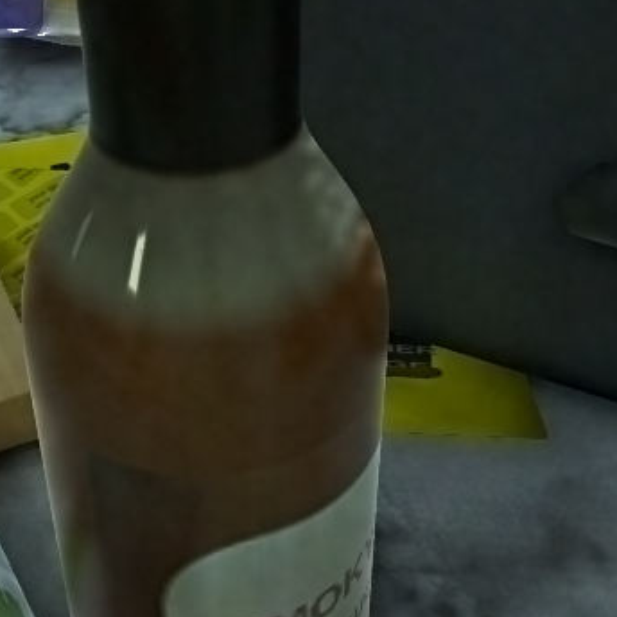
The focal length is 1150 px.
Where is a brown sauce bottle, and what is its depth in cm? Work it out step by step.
Pixel: (214, 492)
Endpoints: (23, 275), (385, 275)
Span in the image = 385 - 23 = 362 px
Actual span ≈ 4.4 cm
Depth = focal length · actual span / span in the image = 1150 · 4.4 / 362 = 14.0 cm
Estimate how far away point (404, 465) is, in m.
0.253
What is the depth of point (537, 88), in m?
0.232
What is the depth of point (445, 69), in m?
0.240
